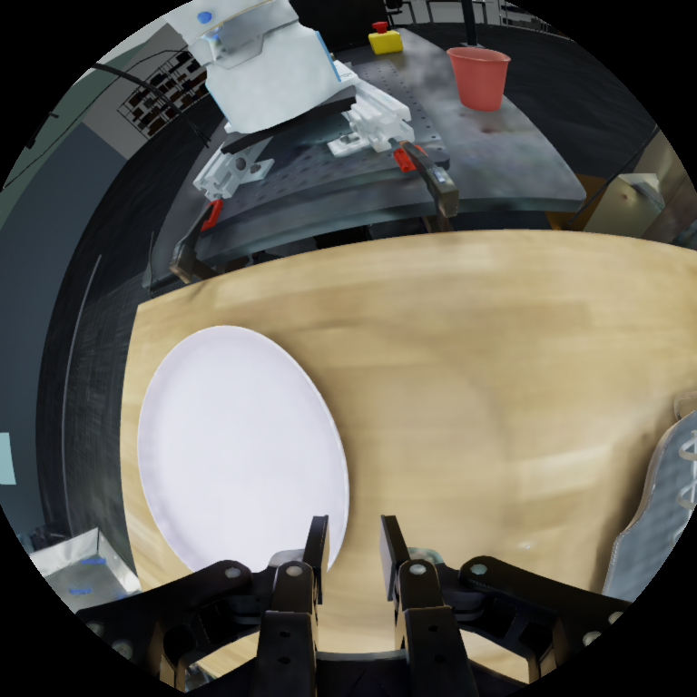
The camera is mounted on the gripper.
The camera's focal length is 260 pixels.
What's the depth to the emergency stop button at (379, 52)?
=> 344 mm
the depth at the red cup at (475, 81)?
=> 169 mm
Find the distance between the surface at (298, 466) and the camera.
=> 173 mm
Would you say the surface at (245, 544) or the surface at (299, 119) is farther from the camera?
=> The surface at (299, 119)
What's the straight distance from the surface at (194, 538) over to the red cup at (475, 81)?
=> 595 mm
